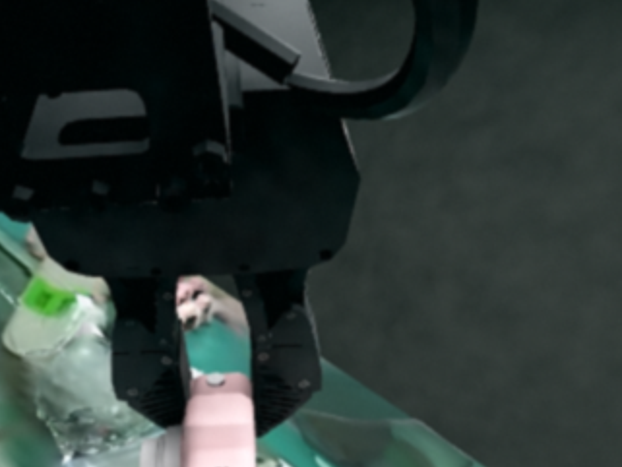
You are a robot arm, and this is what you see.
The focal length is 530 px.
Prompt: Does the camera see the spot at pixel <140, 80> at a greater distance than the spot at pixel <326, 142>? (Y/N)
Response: N

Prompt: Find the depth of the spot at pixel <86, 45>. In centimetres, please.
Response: Somewhere near 6.8 cm.

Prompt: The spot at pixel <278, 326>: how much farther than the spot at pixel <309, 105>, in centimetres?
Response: It's 7.9 cm deeper.

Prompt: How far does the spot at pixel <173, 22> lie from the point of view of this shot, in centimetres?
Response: I'd estimate 6.8 cm.

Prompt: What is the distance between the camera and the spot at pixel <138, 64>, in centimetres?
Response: 7.1 cm, roughly.

